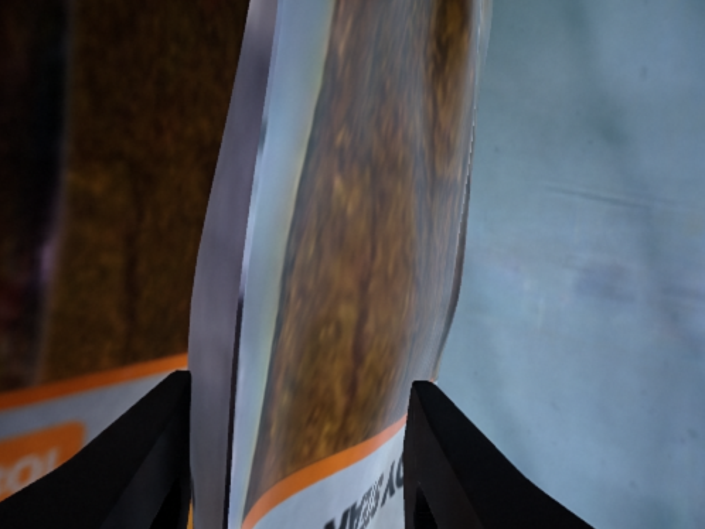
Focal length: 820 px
The point at 258,176 closer than the point at 319,347? Write 1 for yes and 0 for no.
1
Guess how far the point at 123,354 is from the lens.
187 millimetres.
Of the two, the point at 353,327 and the point at 446,478, which one is farther back?
The point at 353,327.
does the camera sit more than 47 millimetres from the point at 474,450
Write 1 for yes and 0 for no.
1
What distance separates the point at 397,358 from the camera?
155 millimetres.
In the actual world, the point at 397,358 is how far from the point at 258,176?
77 millimetres.
